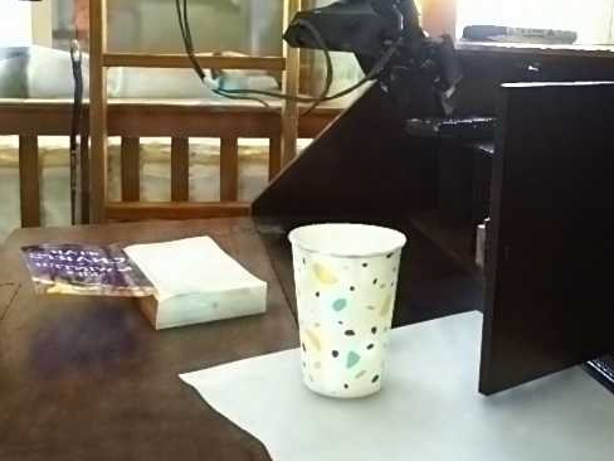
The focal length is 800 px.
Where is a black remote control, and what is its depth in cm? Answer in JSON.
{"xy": [483, 122], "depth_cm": 100.6}
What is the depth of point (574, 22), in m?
1.296
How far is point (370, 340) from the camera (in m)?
0.572
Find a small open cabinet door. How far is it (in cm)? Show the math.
Pixel: (547, 273)
Endpoints: (535, 380), (563, 83)
Span in the image = √((563 - 535)² + (380 - 83)²) = 298 px
Real span ≈ 22.3 cm
Depth = focal length × real span / span in the image = 800 × 22.3 / 298 = 59.9 cm
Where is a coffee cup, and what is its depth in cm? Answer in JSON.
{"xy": [340, 305], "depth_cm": 56.0}
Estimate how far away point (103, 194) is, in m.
1.544
